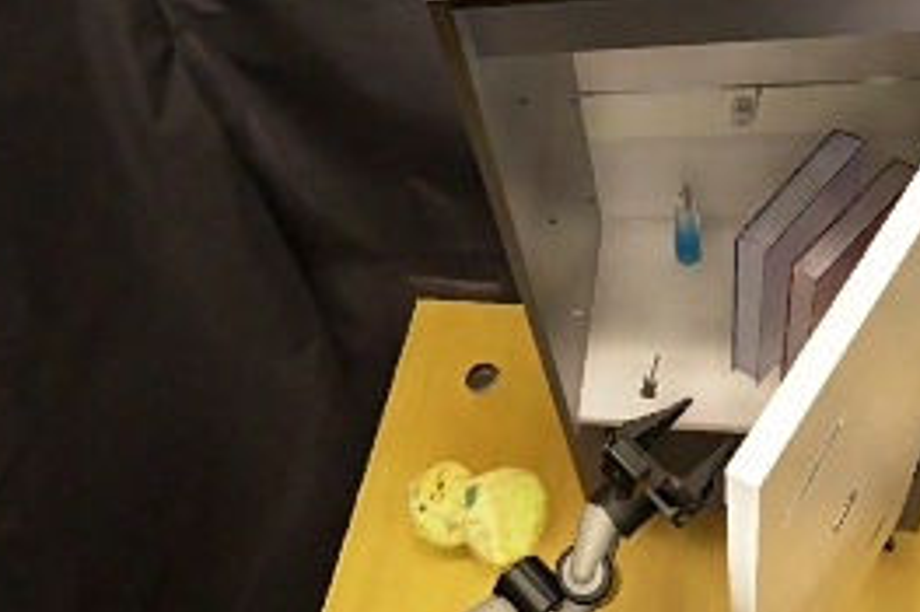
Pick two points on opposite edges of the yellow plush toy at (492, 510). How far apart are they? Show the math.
True size: about 19.8 cm
Edges: (409, 483), (541, 527)
Apparent size = sqrt((541 - 409)^2 + (527 - 483)^2) = 139 px
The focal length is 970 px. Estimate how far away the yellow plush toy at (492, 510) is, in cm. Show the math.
Distance from the camera = focal length * true size / apparent size = 970 * 19.8 / 139 = 138.2 cm
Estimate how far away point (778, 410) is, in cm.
44.2
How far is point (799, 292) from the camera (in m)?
0.910
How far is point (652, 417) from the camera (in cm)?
96.7
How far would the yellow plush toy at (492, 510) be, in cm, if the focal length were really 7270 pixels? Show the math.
Distance from the camera = focal length * true size / apparent size = 7270 * 19.8 / 139 = 1035.6 cm
